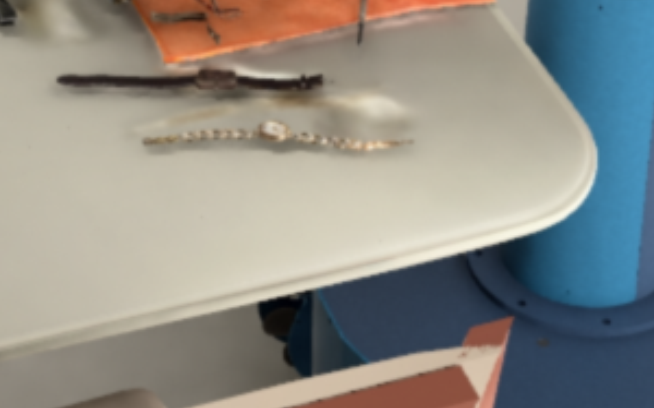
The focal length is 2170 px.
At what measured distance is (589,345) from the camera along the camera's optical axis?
2.15 metres

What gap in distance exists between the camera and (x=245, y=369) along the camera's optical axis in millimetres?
2512

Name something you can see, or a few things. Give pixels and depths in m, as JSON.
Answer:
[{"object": "dark strap watch", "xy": [225, 77], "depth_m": 1.625}, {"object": "orange cloth", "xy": [306, 3], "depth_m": 1.716}, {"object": "gold chain watch", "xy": [273, 127], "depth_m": 1.578}]

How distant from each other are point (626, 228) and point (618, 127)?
0.405 ft

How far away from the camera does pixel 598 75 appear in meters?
2.01

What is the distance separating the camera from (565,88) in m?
2.04

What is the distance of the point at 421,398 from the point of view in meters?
1.05

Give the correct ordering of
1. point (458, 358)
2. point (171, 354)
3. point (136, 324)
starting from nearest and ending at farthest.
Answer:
1. point (458, 358)
2. point (136, 324)
3. point (171, 354)

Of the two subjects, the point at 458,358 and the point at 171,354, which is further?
the point at 171,354

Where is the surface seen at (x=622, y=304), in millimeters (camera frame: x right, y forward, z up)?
(297, 2179, -101)

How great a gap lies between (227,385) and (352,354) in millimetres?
380

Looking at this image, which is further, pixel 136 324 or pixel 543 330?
pixel 543 330

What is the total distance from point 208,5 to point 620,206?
570mm

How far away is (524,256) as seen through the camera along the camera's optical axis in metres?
2.18

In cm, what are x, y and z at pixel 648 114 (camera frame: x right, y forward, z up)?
(30.4, 204.4, 8.4)

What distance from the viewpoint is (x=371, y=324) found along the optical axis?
7.107 ft

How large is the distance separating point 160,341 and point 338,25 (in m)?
0.93

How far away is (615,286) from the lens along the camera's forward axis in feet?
7.09
